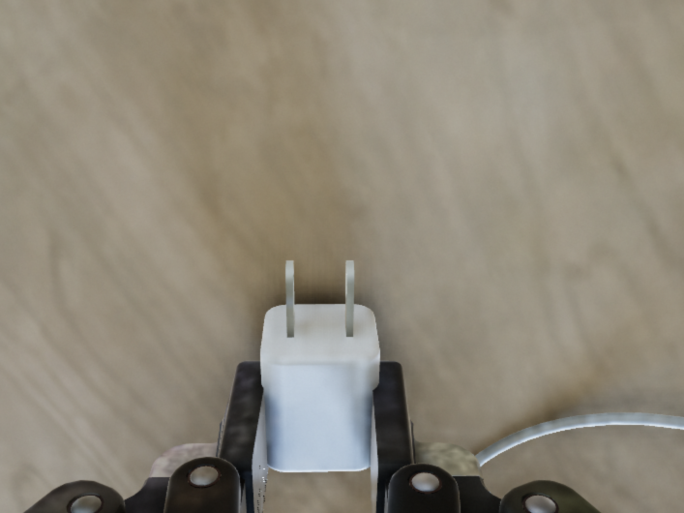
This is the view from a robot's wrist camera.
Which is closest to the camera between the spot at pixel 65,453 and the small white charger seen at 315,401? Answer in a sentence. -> Of the spot at pixel 65,453 and the small white charger seen at 315,401, the camera is closer to the small white charger seen at 315,401.
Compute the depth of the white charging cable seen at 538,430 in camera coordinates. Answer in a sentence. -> The white charging cable seen at 538,430 appears at a camera distance of 190mm.
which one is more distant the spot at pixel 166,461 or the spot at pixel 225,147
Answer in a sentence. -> Between the spot at pixel 225,147 and the spot at pixel 166,461, the one that lies farther from the camera is the spot at pixel 225,147.
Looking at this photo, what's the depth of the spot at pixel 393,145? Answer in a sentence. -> Seen from the camera, the spot at pixel 393,145 lies at a depth of 164mm.
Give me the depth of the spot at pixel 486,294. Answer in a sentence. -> Looking through the camera, the spot at pixel 486,294 is about 178mm away.
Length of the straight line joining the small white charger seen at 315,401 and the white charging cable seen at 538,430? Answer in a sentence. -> In the real scene, the small white charger seen at 315,401 and the white charging cable seen at 538,430 are separated by 67mm, point to point.
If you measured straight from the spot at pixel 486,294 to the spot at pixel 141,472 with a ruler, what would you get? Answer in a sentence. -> distance from the spot at pixel 486,294 to the spot at pixel 141,472 is roughly 101mm
